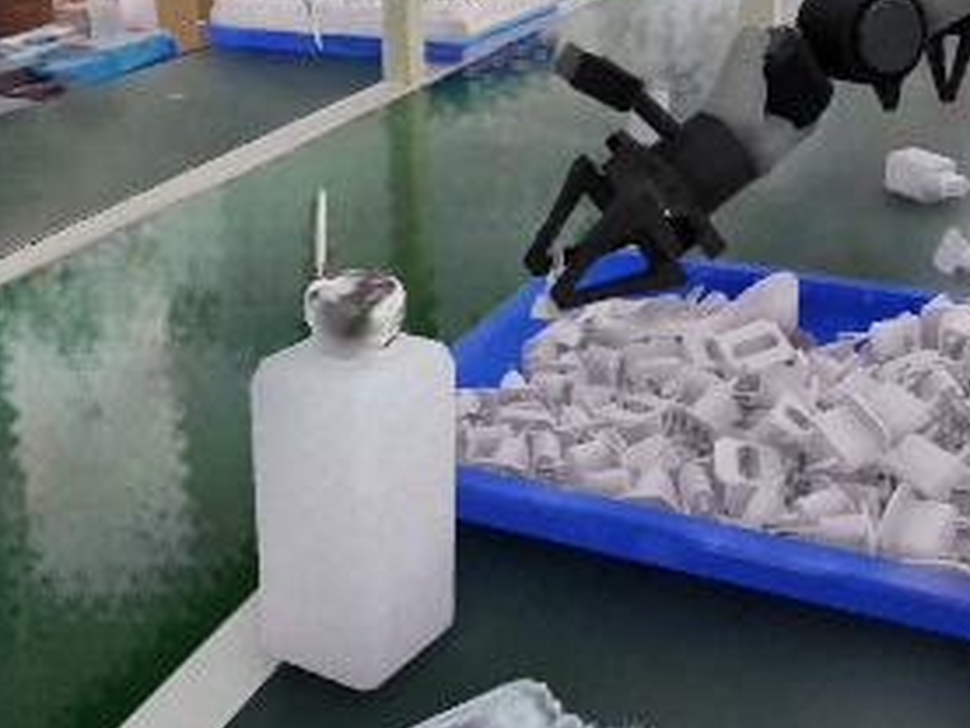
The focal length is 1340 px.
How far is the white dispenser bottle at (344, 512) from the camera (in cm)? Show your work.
Physical span ~ 8.3 cm
Endpoints: (256, 517), (454, 507)
Apparent span = sqrt((454 - 256)**2 + (517 - 507)**2) = 198 px
Distance = focal length * physical span / apparent span = 1340 * 8.3 / 198 = 56.2 cm
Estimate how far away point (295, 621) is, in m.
0.563
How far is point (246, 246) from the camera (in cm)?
110.1
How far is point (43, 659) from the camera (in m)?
0.588
